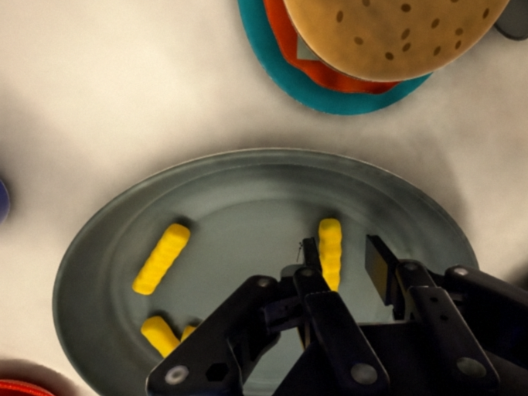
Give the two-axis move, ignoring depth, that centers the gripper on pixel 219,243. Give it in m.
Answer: left: 0.07 m, then up: 0.00 m
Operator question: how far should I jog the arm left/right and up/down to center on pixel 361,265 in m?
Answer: right: 0.02 m, then down: 0.02 m
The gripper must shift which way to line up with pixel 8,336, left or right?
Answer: left
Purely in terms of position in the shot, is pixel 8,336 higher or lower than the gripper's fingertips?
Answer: lower
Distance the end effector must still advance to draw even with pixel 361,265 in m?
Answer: 0.02 m
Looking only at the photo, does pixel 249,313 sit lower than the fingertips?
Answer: yes
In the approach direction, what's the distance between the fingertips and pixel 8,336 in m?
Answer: 0.03 m
